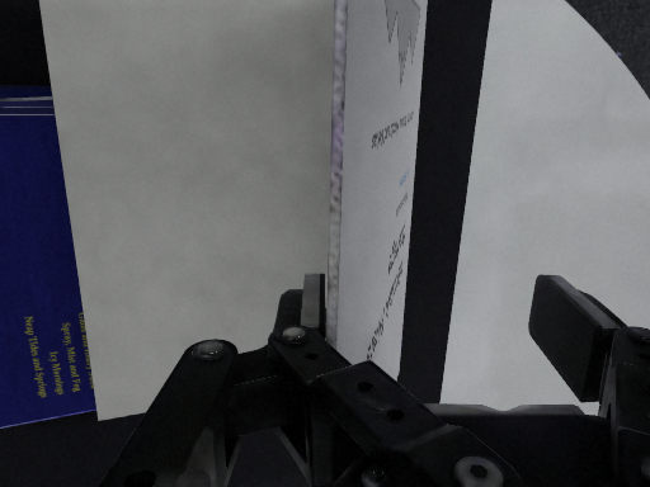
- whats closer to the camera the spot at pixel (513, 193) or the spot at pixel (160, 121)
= spot at pixel (160, 121)
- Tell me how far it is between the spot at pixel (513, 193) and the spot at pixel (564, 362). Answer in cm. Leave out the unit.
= 29.1
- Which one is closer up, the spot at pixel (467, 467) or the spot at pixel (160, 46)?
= spot at pixel (467, 467)
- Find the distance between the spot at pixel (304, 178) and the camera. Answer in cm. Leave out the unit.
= 26.8
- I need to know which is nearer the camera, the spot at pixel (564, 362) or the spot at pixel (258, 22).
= spot at pixel (564, 362)
